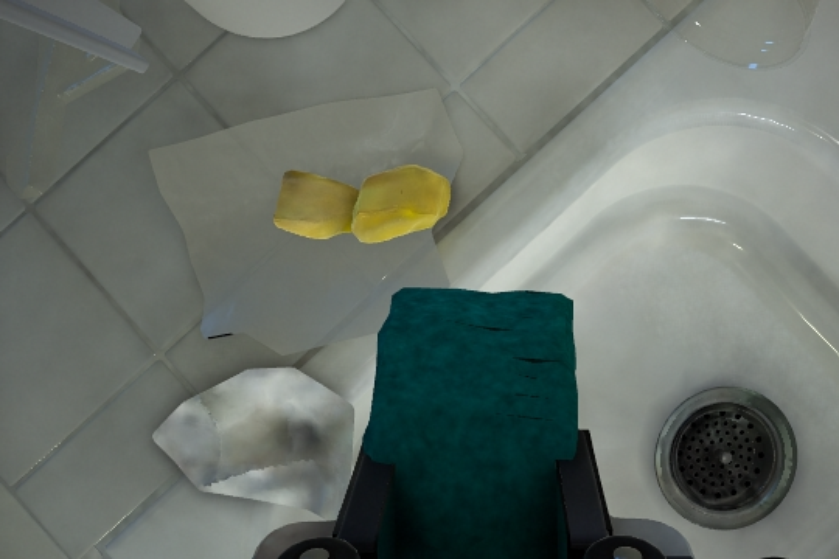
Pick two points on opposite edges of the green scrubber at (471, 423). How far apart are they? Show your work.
Physical span ≈ 3.7 cm
Edges: (368, 423), (577, 423)
Apparent span = 577 - 368 = 209 px
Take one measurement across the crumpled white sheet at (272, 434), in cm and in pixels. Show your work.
Physical span ≈ 10.0 cm
Edges: (172, 412), (352, 453)
Apparent span = sqrt((352 - 172)^2 + (453 - 412)^2) = 185 px
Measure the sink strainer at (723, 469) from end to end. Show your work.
Physical span ≈ 8.7 cm
Edges: (723, 402), (723, 510)
Apparent span = 510 - 402 = 108 px
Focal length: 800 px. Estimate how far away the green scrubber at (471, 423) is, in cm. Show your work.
Depth = focal length * physical span / apparent span = 800 * 3.7 / 209 = 14.2 cm
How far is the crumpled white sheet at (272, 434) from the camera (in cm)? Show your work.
Depth = focal length * physical span / apparent span = 800 * 10.0 / 185 = 43.2 cm
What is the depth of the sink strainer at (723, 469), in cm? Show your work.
Depth = focal length * physical span / apparent span = 800 * 8.7 / 108 = 64.4 cm
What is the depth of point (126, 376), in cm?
44.9
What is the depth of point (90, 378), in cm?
44.9
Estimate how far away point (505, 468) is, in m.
0.139
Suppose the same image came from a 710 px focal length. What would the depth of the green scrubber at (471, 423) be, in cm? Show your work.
Depth = focal length * physical span / apparent span = 710 * 3.7 / 209 = 12.6 cm
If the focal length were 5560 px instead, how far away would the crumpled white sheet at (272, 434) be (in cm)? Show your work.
Depth = focal length * physical span / apparent span = 5560 * 10.0 / 185 = 300.5 cm
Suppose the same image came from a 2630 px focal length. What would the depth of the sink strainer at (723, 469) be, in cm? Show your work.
Depth = focal length * physical span / apparent span = 2630 * 8.7 / 108 = 211.9 cm
